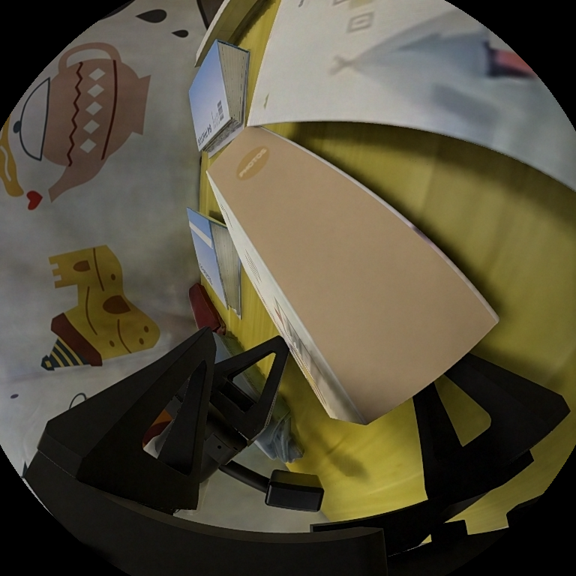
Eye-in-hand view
the surface at (113, 343) depth estimate (mm): 356
estimated depth of the surface at (127, 138) (mm): 254
real distance the blue album at (221, 115) to the beige album at (340, 284) (mm): 254
straight-line distance the surface at (322, 259) to the surface at (288, 370) (mm): 171
the beige album at (340, 284) camera distance (mm): 71
